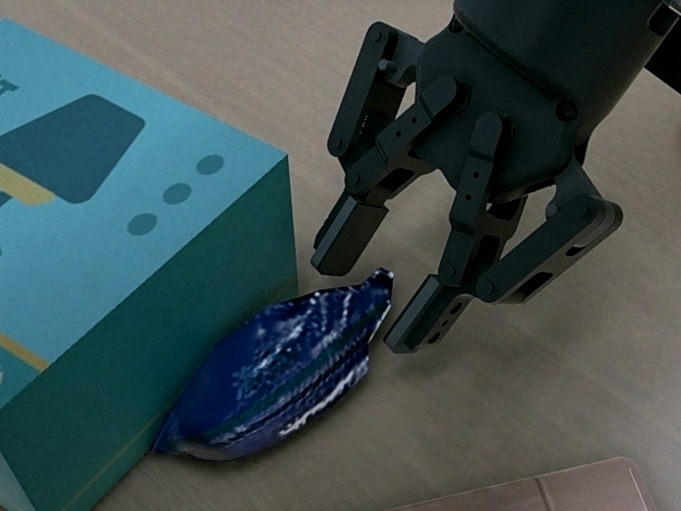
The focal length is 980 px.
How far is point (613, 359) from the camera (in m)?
0.448
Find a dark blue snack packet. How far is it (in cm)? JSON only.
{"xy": [235, 399], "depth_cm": 38.3}
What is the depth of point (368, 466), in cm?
40.9
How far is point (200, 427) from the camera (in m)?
0.385
